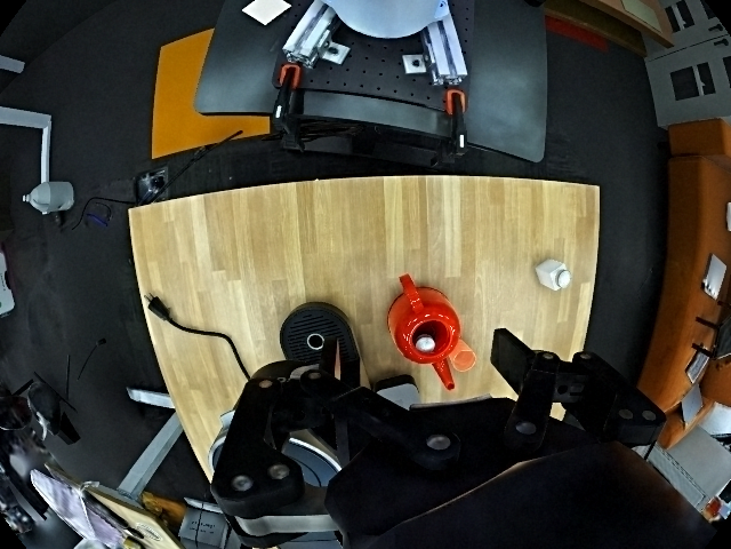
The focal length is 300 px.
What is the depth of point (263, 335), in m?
0.49
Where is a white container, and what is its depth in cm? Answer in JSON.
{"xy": [552, 276], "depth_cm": 42.8}
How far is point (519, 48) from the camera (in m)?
0.38
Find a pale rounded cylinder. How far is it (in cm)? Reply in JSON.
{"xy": [43, 201], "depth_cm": 88.2}
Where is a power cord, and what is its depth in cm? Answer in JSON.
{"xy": [157, 310], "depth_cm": 46.0}
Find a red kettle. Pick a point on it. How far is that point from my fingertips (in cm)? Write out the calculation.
Where the fingertips would meet: pixel (415, 341), depth ≈ 16.9 cm
Red kettle: pixel (404, 312), depth ≈ 41.9 cm
Forward = object depth − fingertip depth = 41.9 − 16.9 = 25.0 cm
Right of the fingertips ≈ 2.7 cm
Down from the fingertips ≈ 1.5 cm
Straight-line distance = √(forward² + right² + down²) = √(25.0² + 2.7² + 1.5²) = 25.2 cm
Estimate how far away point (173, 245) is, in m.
0.45
